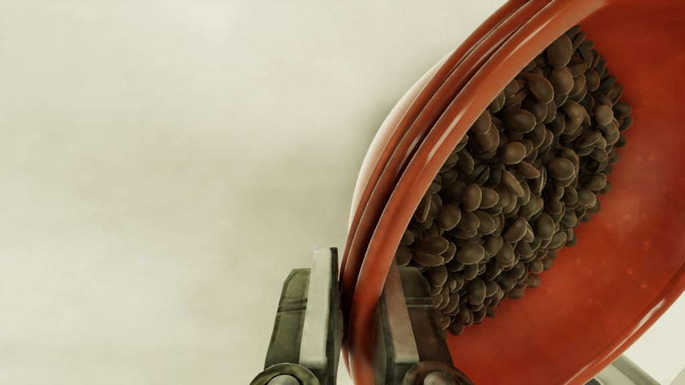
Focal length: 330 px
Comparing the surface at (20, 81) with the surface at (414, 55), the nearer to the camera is the surface at (20, 81).
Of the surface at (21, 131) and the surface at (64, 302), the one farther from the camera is the surface at (64, 302).
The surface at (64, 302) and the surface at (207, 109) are 10cm apart.
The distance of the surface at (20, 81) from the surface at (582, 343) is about 24cm.
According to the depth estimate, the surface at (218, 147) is 13cm from the camera.
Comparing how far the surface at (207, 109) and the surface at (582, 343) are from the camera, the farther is the surface at (582, 343).
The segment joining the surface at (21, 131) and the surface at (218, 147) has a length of 6cm.
